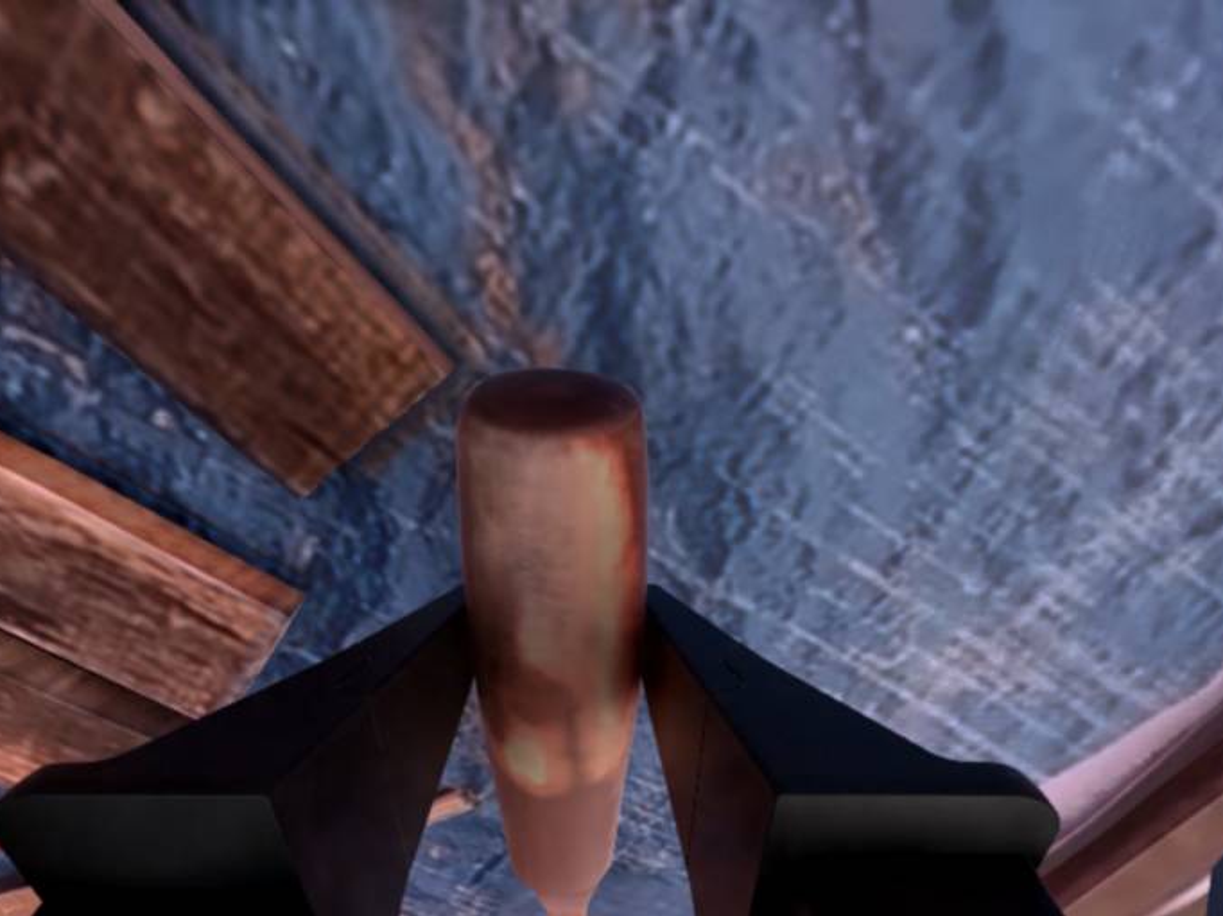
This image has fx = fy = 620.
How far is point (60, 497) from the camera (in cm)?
15.4
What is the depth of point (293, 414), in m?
0.133
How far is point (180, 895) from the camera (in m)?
0.065
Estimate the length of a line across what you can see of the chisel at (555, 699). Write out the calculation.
Real size ≈ 3.1 cm
Edge pixels: (477, 699), (638, 699)
Apparent size = 638 - 477 = 161 px
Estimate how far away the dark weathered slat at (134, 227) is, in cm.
12.6
